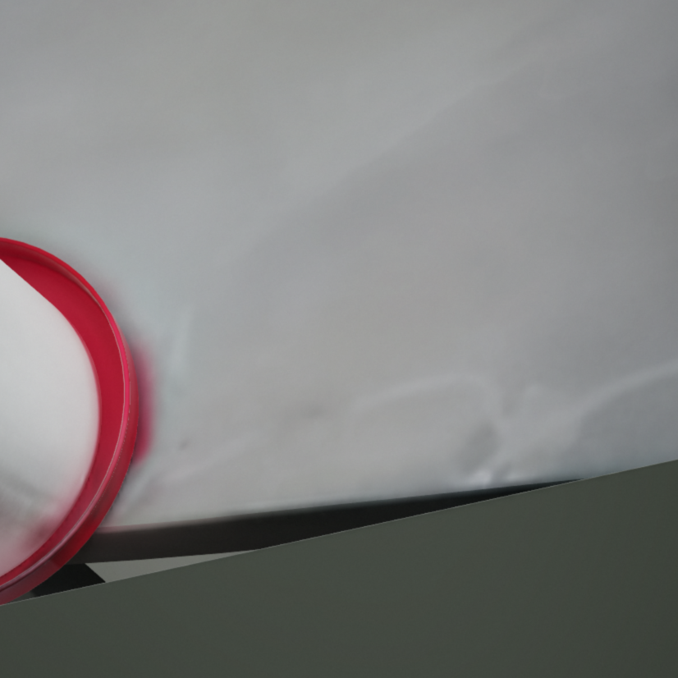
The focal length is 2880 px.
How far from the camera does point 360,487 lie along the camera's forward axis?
1.259 meters

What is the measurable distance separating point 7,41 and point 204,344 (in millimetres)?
204

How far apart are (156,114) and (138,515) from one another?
202 mm

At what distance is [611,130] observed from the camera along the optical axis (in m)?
1.293

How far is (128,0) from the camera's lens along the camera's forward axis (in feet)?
4.583

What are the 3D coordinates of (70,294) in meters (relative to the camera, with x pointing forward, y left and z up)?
(1.338, 0.125, 0.021)

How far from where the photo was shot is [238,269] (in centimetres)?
132.0

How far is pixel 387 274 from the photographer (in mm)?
1297

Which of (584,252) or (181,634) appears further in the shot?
(584,252)

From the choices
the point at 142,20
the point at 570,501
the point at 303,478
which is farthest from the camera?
the point at 142,20

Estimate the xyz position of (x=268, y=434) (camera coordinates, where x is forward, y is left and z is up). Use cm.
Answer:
(128.2, 3.1, -4.3)

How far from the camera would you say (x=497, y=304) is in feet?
4.183

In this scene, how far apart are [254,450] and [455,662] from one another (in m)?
0.454

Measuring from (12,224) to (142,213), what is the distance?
6.6cm

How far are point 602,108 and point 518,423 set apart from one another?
0.154 meters

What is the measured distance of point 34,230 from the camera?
1.361 m

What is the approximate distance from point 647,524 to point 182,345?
0.502 meters

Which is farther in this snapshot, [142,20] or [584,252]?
[142,20]

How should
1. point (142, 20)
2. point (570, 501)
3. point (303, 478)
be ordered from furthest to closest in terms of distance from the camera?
point (142, 20) > point (303, 478) > point (570, 501)

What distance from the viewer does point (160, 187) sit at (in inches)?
53.13

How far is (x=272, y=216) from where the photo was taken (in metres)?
1.326

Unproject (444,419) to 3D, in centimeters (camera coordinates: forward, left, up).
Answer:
(126.1, -4.6, -3.5)
